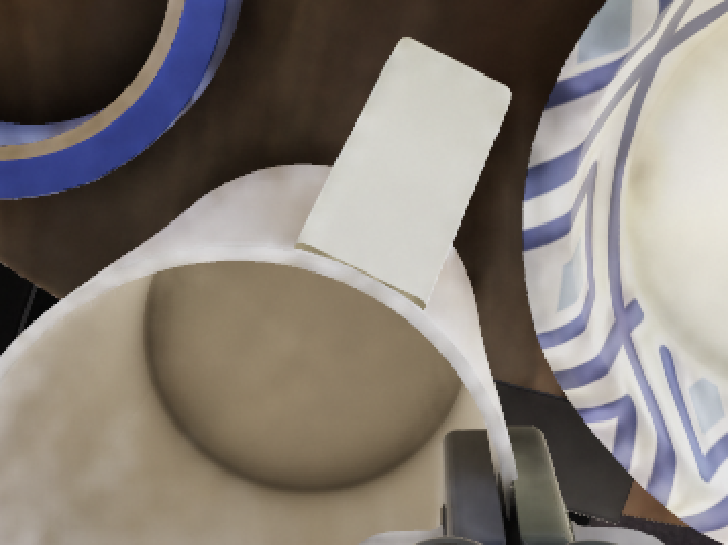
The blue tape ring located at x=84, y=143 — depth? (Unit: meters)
It's 0.230 m away.
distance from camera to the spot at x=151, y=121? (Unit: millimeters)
I'd say 229 mm.
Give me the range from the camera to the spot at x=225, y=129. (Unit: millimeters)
It's about 252 mm away.
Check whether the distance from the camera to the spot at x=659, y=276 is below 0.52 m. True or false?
True
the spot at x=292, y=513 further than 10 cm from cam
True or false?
True
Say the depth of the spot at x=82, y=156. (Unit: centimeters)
Approximately 23.1 cm.
